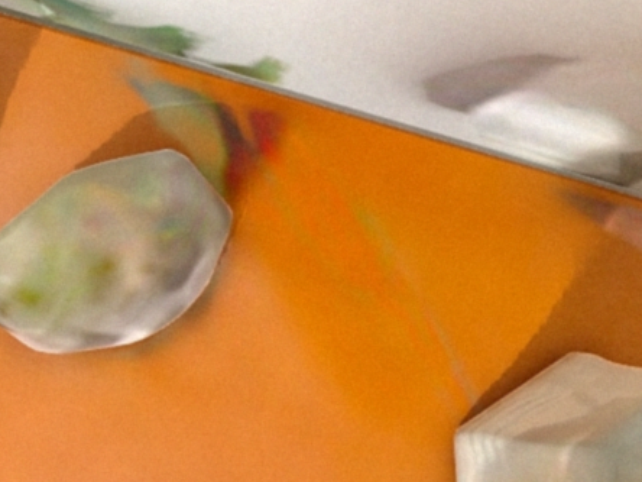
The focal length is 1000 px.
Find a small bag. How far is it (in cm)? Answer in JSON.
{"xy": [41, 280], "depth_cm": 30.8}
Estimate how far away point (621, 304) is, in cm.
41.3
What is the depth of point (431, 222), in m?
0.400
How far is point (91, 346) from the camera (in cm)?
34.4
